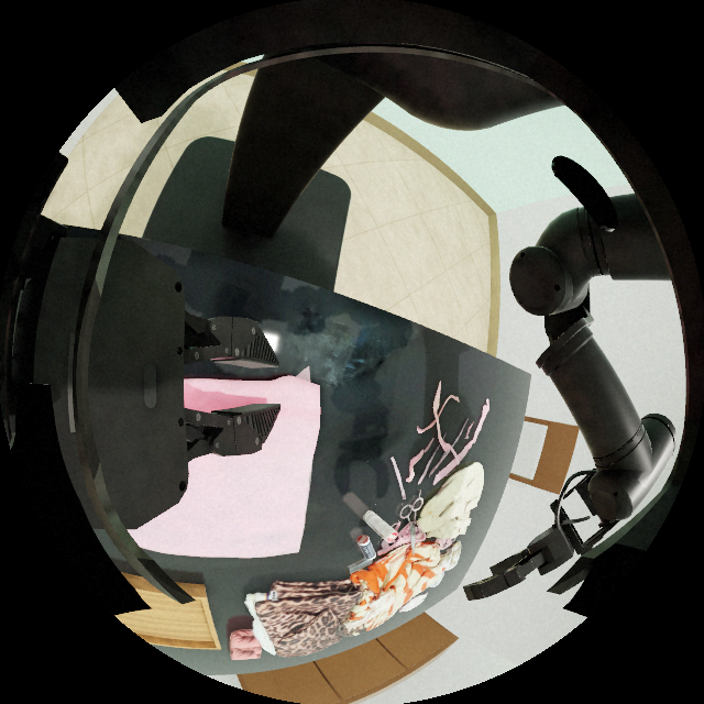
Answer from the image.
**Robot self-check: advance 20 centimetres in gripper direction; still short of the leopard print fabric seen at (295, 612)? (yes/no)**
no

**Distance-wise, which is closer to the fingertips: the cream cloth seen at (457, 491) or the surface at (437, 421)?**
the surface at (437, 421)

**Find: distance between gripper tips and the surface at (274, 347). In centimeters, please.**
about 5.2 centimetres

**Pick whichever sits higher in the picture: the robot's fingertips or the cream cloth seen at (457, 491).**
the robot's fingertips

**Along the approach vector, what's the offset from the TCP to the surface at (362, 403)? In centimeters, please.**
about 10.8 centimetres

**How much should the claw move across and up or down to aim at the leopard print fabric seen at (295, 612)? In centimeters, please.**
2.0 centimetres to the left / 37.9 centimetres down

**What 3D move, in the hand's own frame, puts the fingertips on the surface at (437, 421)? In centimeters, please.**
19.8 centimetres to the right / 6.3 centimetres down / 19.2 centimetres forward

